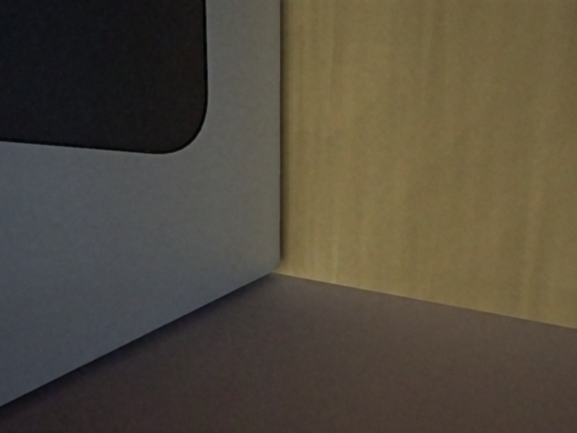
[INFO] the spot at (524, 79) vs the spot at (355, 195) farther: The spot at (355, 195).
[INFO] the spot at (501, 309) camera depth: 3.0 inches.
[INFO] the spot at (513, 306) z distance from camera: 2.9 inches.
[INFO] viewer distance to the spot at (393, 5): 3.2 inches.
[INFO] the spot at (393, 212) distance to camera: 3.4 inches.
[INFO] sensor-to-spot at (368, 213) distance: 3.5 inches.
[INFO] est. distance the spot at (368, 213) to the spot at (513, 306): 1.6 inches.
